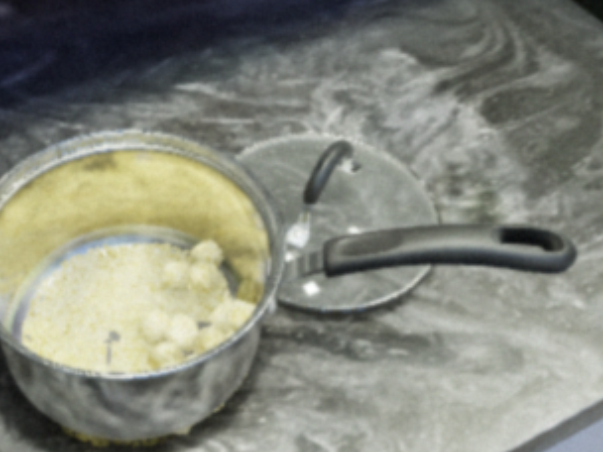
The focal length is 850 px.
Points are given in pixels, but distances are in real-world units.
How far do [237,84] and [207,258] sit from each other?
214 mm

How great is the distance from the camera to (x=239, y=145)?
664mm

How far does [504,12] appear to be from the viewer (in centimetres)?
81.6

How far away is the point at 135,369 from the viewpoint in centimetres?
51.5

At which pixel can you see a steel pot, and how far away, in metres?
[108,207], 0.555 metres

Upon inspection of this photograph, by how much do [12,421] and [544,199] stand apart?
16.08 inches

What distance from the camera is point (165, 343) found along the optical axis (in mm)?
513

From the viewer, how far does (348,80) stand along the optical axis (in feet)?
2.393

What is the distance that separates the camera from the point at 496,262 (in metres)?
0.460

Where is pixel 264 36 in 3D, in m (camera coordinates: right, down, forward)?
(-0.033, -0.170, 0.760)

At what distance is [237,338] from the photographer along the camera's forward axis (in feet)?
1.411

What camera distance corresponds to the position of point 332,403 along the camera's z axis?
52.6 cm

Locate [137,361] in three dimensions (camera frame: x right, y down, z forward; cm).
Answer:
(-10.0, 8.3, 51.6)

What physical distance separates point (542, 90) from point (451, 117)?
92 millimetres
